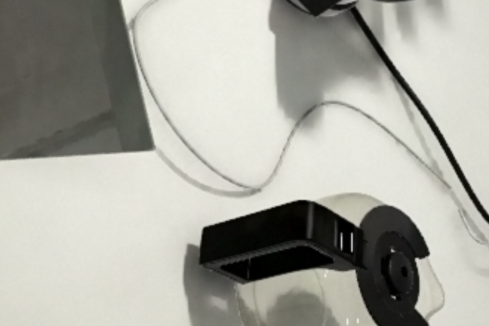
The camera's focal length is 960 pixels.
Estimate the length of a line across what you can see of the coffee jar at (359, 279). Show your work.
Actual size ≈ 13.8 cm
Edge pixels: (240, 314), (428, 259)
Apparent size = √((428 - 240)² + (314 - 259)²) = 196 px
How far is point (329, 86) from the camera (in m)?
0.79
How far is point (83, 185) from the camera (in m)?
0.56
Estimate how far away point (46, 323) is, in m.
0.52
